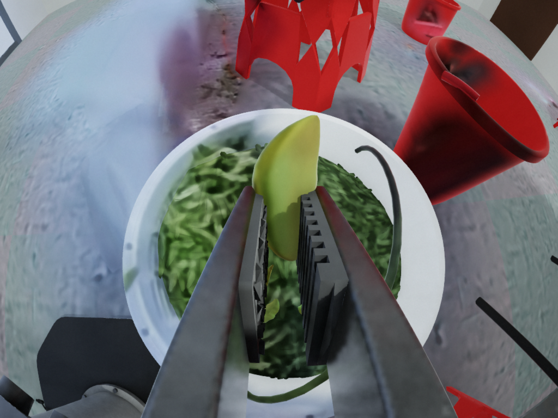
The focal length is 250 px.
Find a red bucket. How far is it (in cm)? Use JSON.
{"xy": [466, 88], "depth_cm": 25.1}
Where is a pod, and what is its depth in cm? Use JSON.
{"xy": [279, 161], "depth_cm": 5.8}
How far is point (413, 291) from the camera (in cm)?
28.5
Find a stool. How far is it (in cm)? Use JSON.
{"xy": [276, 33], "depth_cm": 52.6}
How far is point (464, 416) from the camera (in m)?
0.253
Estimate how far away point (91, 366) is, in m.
0.354
